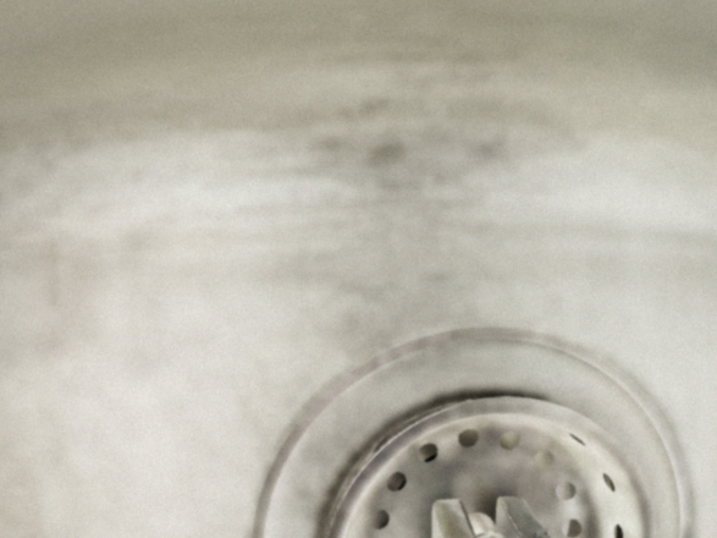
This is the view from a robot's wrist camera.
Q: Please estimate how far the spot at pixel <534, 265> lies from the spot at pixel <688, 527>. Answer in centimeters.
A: 8.4cm
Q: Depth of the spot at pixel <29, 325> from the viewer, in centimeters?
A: 14.9cm
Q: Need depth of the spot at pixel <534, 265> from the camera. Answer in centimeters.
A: 15.2cm
